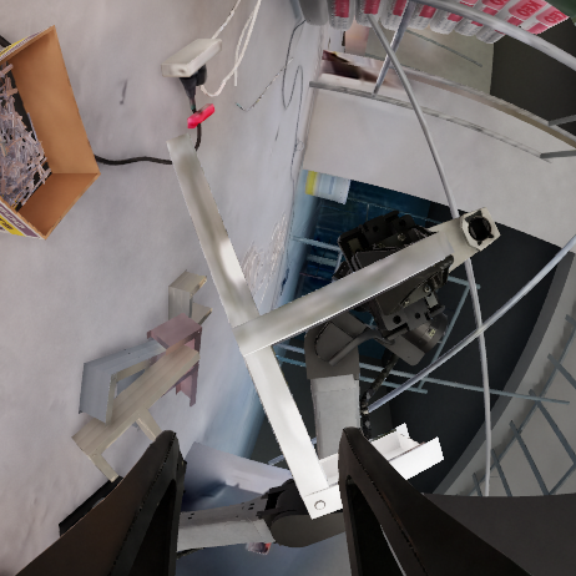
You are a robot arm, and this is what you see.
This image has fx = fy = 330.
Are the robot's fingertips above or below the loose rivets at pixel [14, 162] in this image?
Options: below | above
below
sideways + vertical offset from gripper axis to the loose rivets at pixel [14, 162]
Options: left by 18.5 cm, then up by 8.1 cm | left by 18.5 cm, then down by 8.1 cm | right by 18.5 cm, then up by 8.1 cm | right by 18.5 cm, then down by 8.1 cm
left by 18.5 cm, then up by 8.1 cm
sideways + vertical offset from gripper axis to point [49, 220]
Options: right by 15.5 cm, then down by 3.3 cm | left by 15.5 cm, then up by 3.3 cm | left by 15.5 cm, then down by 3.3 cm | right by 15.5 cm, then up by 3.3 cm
left by 15.5 cm, then up by 3.3 cm
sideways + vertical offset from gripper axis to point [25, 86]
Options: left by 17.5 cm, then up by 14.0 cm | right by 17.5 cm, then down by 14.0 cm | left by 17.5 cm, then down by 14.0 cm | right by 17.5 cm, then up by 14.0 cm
left by 17.5 cm, then up by 14.0 cm
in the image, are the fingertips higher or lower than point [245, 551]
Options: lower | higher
higher
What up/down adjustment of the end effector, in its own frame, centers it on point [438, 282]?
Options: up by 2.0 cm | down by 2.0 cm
down by 2.0 cm
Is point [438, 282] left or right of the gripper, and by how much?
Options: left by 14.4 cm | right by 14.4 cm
right by 14.4 cm
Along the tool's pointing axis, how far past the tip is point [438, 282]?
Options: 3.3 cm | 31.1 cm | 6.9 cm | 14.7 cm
14.7 cm
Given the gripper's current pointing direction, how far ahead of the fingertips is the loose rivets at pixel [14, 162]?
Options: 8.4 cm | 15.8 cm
15.8 cm
